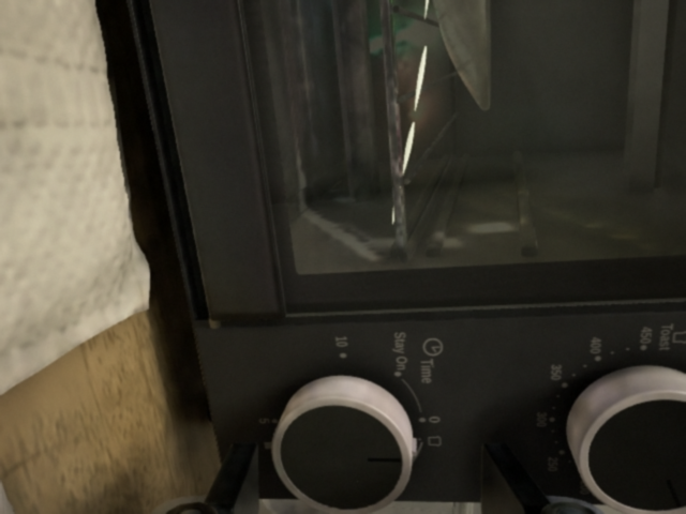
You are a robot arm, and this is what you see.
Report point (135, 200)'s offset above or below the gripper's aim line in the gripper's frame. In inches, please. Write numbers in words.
Three inches up
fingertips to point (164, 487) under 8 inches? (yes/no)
Yes
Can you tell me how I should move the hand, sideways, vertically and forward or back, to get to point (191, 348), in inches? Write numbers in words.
Three inches to the left, then one inch up, then two inches forward
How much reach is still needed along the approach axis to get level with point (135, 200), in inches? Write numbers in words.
One inch
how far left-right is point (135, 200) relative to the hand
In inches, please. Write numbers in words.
Three inches to the left
